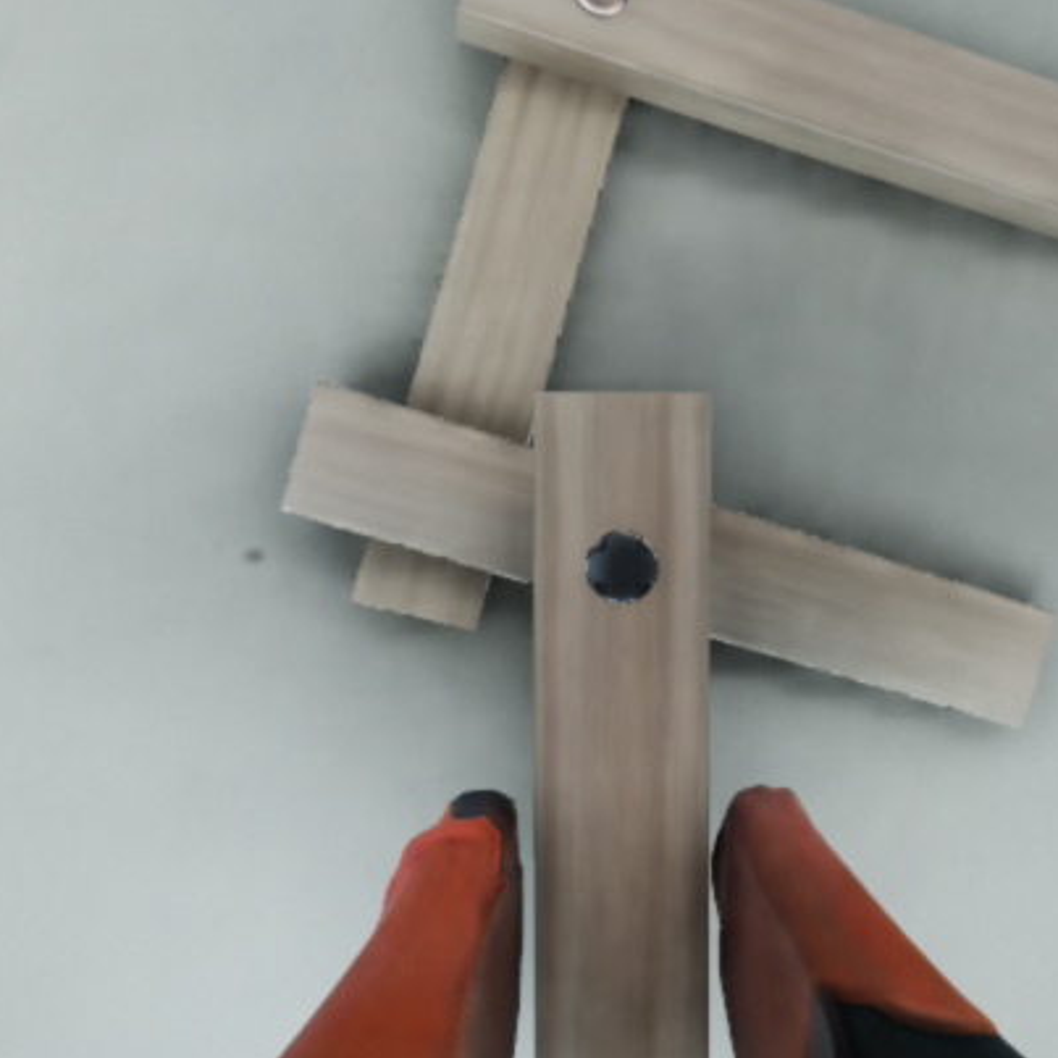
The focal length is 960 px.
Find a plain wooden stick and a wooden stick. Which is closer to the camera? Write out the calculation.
Plain wooden stick: at (859, 634), depth ≈ 13.5 cm
Wooden stick: at (594, 996), depth ≈ 10.0 cm
Comparison: 10.0 < 13.5
Closer to the camera: wooden stick
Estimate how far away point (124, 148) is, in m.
0.140
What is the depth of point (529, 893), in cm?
14.4
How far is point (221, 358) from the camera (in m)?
0.141
